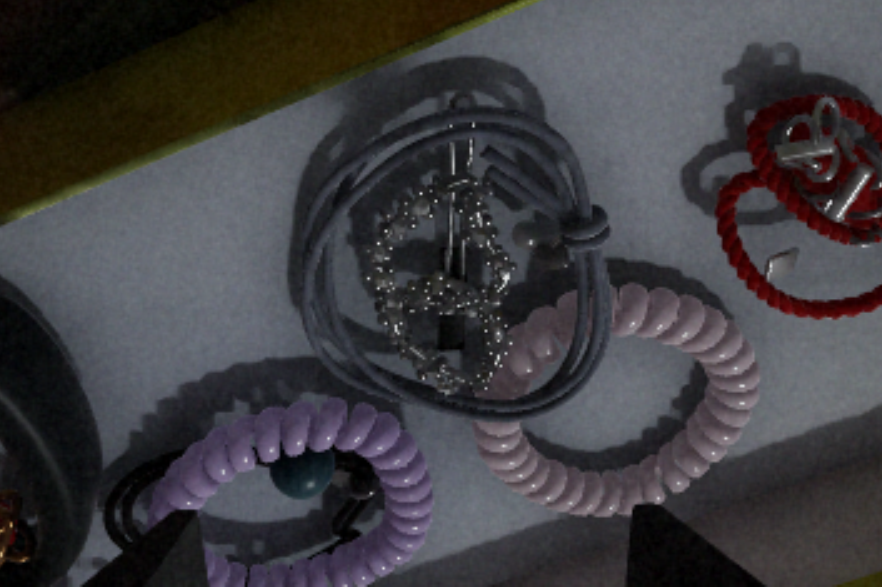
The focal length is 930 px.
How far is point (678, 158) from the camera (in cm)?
14.8
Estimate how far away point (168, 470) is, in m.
0.167
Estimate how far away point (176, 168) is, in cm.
13.9
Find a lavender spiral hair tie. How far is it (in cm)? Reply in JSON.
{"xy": [391, 465], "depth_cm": 16.6}
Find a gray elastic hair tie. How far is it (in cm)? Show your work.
Pixel: (578, 238)
Endpoints: (300, 263), (604, 263)
Apparent size = 604 − 300 = 304 px
Actual size ≈ 4.7 cm
Distance from the camera = focal length × actual size ÷ apparent size = 930 × 4.7 ÷ 304 = 14.4 cm
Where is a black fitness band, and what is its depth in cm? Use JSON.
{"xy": [41, 445], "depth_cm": 14.5}
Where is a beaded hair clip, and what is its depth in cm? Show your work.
Pixel: (445, 281)
Endpoints: (372, 294), (509, 253)
Apparent size = √((509 − 372)² + (294 − 253)²) = 143 px
Actual size ≈ 2.3 cm
Distance from the camera = focal length × actual size ÷ apparent size = 930 × 2.3 ÷ 143 = 15.0 cm
